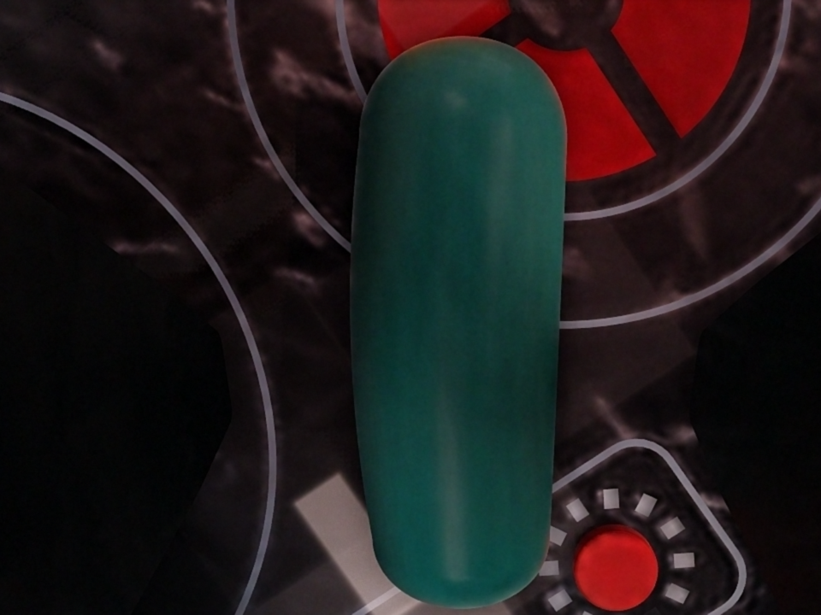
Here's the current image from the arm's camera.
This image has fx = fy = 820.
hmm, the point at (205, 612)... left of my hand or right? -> Left.
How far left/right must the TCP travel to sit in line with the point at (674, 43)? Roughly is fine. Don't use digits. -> Right by three centimetres.
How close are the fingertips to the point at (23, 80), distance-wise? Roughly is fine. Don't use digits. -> Seven centimetres.
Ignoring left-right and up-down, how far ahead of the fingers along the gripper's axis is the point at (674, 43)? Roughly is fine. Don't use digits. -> Three centimetres.
